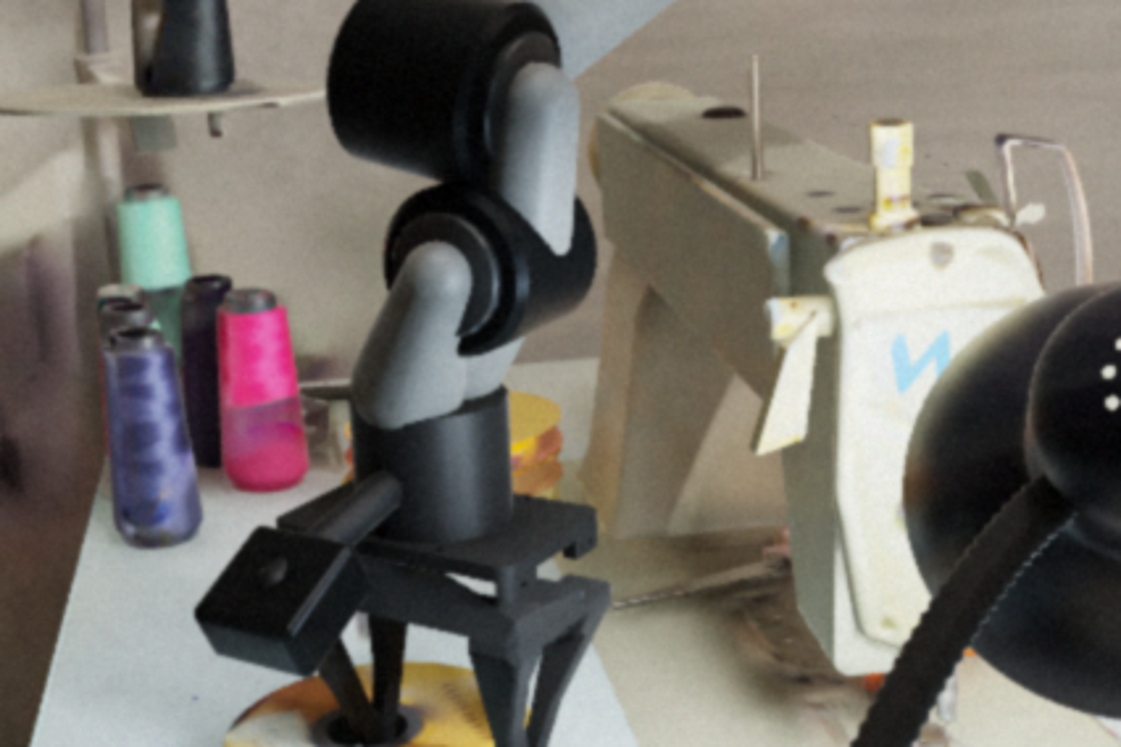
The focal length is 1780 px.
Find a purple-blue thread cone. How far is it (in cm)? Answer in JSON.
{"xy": [161, 506], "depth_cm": 93.7}
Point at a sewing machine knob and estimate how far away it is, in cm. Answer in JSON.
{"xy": [885, 209], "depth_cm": 58.4}
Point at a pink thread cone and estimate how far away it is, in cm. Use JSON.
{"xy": [246, 335], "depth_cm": 100.0}
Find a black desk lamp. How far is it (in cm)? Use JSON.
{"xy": [1119, 469], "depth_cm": 33.8}
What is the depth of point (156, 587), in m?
0.891
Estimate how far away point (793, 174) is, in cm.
70.4
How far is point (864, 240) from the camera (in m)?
0.579
